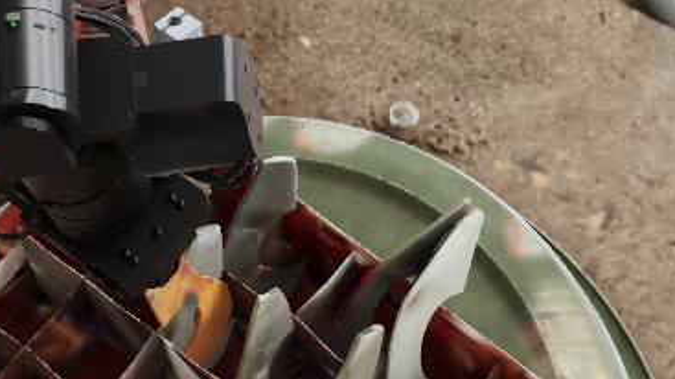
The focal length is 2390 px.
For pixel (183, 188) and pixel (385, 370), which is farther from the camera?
pixel (385, 370)
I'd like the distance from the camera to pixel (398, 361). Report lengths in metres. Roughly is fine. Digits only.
1.4
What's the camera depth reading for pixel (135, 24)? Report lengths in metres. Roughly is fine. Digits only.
1.7
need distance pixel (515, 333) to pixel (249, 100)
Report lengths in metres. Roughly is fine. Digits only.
0.5
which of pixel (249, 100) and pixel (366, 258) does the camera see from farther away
pixel (366, 258)
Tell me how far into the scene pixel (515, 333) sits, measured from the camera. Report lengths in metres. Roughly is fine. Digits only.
1.6
